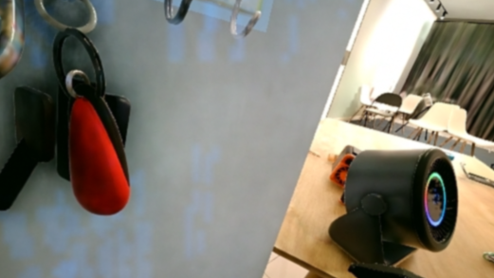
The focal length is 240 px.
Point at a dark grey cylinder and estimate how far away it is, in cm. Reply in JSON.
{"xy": [420, 199], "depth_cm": 29.3}
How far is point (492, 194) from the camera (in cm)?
73.5
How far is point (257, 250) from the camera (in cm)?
33.3
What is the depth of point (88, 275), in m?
0.16
